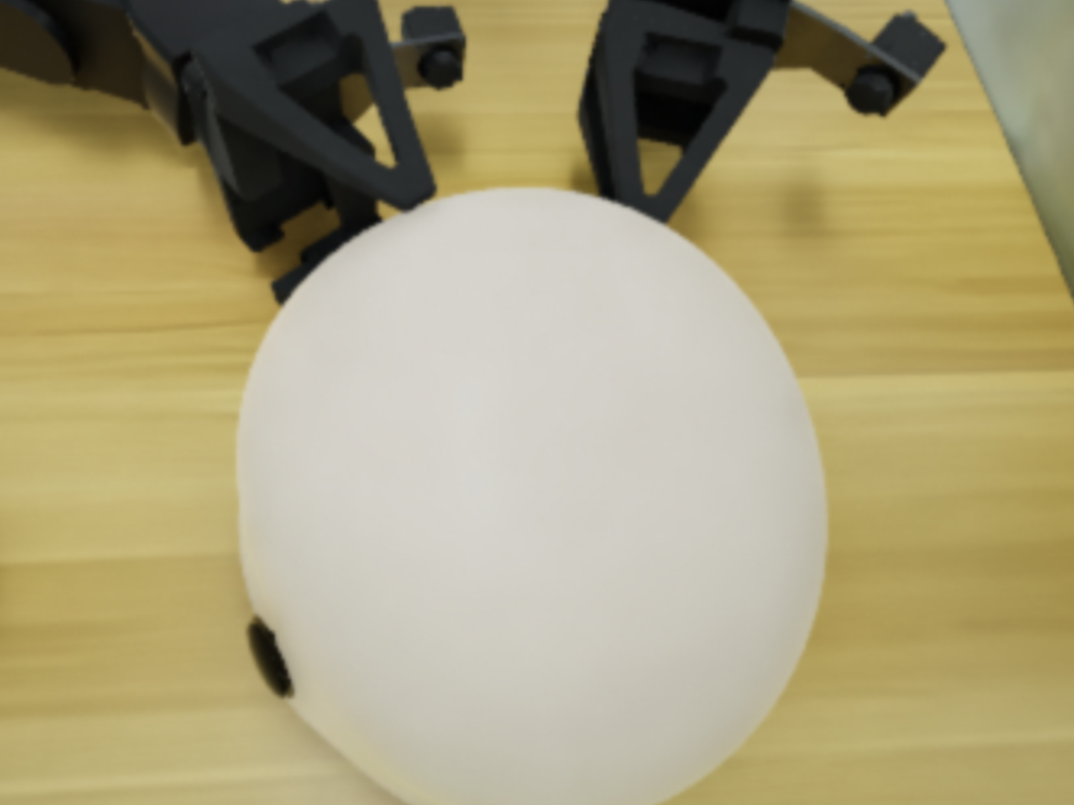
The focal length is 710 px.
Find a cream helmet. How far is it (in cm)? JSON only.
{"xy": [574, 625], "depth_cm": 18.5}
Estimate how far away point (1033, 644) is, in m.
0.32
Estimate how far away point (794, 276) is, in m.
0.39
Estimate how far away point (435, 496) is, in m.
0.18
